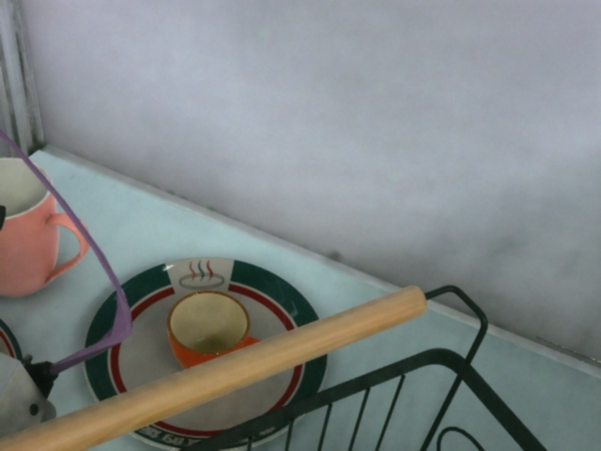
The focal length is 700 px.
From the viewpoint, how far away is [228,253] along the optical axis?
694mm

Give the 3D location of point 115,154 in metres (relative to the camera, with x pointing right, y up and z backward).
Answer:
(-0.207, 0.079, -0.781)

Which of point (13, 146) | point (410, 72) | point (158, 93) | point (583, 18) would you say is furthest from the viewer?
point (158, 93)

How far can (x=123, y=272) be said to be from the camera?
2.157 feet

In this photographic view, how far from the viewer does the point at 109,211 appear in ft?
2.354

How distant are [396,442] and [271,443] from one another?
0.330 ft

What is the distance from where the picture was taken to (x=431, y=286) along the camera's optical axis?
0.703 metres

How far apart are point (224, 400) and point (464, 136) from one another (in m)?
0.294

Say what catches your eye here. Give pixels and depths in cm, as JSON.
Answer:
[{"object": "black dish rack", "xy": [381, 313], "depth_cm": 39.0}]

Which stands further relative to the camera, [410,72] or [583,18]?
[410,72]

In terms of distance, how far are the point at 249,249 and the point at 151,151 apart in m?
0.160

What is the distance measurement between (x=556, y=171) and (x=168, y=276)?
0.348 meters

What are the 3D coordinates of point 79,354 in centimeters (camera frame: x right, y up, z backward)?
(-12.6, -7.4, -39.8)

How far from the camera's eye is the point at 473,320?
2.262 feet

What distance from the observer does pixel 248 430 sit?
0.382 m

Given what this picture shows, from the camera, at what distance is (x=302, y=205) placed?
71.0cm

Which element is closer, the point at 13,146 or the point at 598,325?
the point at 13,146

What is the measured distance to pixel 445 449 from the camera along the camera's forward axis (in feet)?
1.833
